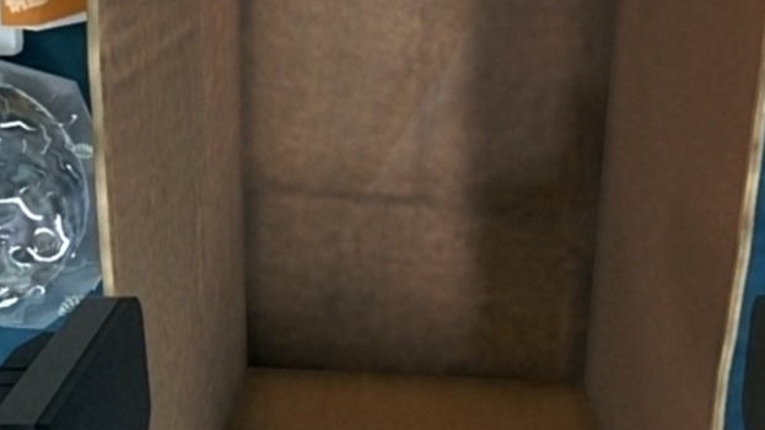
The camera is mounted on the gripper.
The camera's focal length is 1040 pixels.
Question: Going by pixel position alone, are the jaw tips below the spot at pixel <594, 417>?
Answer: No.

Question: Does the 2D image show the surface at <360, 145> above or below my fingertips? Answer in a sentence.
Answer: The surface at <360, 145> appears above the fingertips in the 2D image.

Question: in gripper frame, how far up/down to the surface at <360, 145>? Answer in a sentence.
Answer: Shift 1.1 inches down.

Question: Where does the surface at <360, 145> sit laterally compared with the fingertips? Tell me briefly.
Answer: Roughly 1.0 inches to the left.

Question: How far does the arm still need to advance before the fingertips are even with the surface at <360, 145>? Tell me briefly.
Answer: 8.5 inches ahead.

